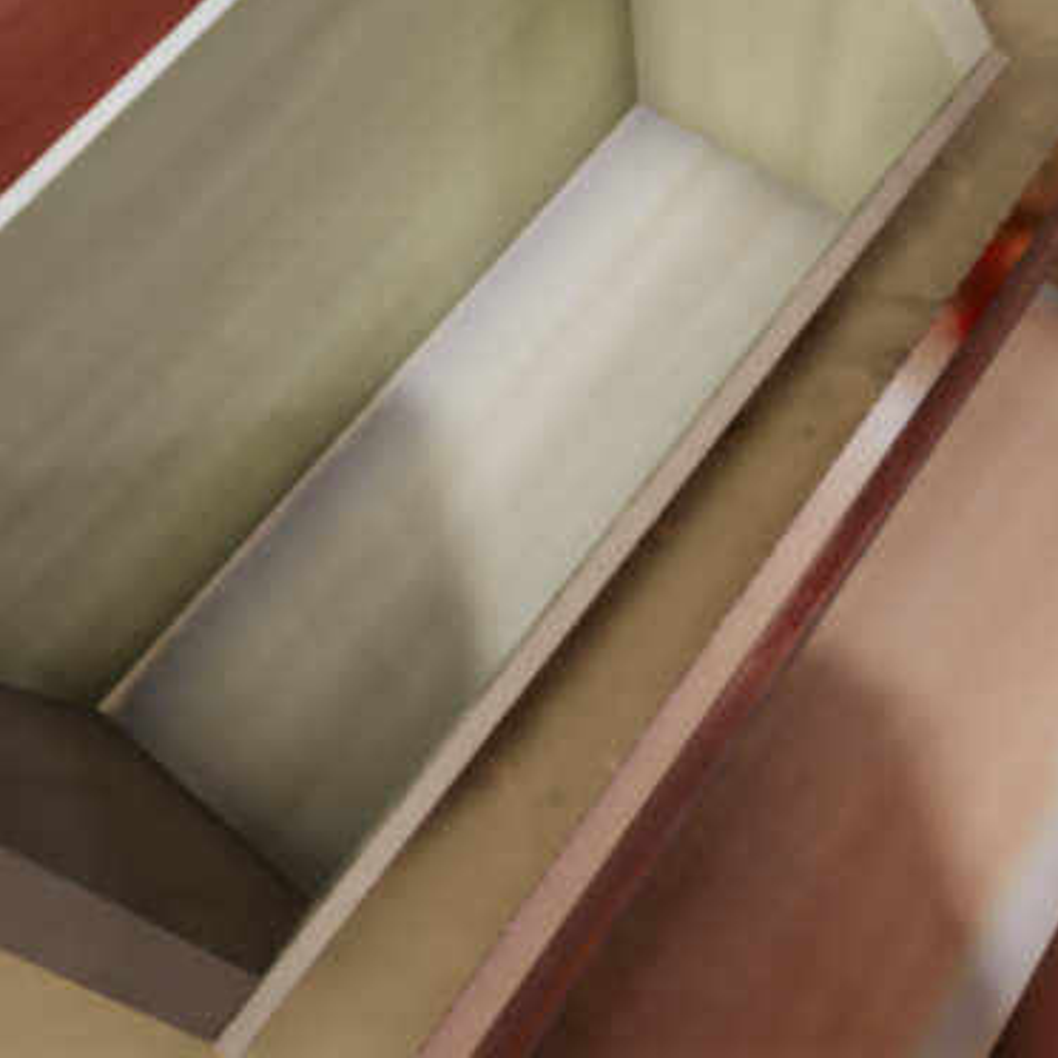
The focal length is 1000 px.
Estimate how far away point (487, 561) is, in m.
0.122
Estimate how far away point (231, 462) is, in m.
0.114
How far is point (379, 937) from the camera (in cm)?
11.1
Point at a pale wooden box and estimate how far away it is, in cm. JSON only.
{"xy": [89, 675], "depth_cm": 11.4}
